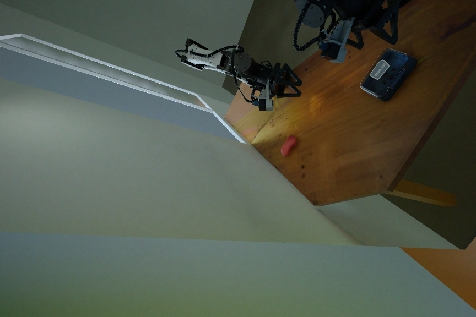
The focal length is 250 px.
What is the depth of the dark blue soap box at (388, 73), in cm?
67.1
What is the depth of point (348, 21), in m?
0.541
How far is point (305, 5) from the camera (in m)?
0.464
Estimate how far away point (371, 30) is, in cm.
51.8
